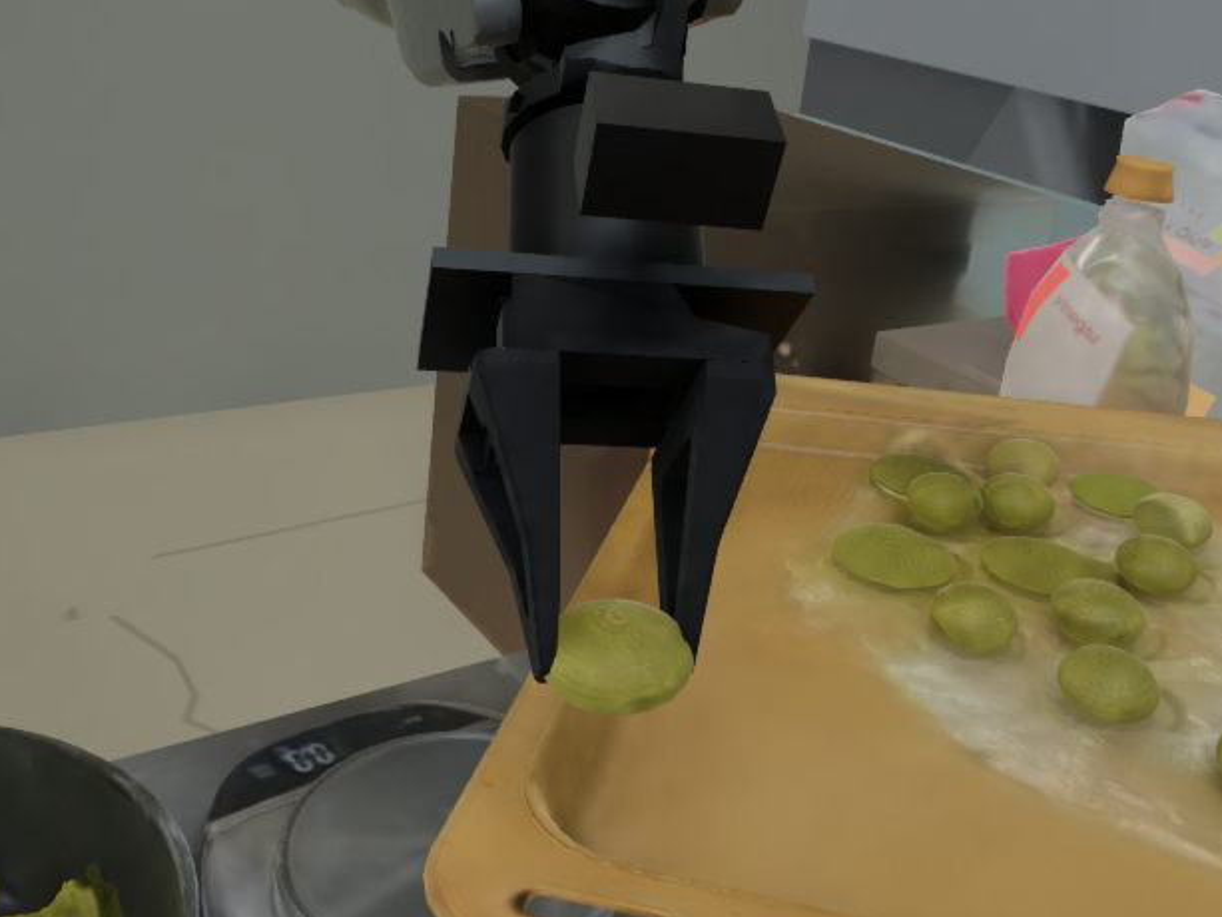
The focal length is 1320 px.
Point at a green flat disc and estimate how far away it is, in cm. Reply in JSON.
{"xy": [917, 565], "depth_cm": 54.7}
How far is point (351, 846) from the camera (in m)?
0.511
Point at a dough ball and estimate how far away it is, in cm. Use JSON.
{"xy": [632, 644], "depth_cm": 31.7}
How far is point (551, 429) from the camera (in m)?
0.323
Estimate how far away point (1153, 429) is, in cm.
70.1
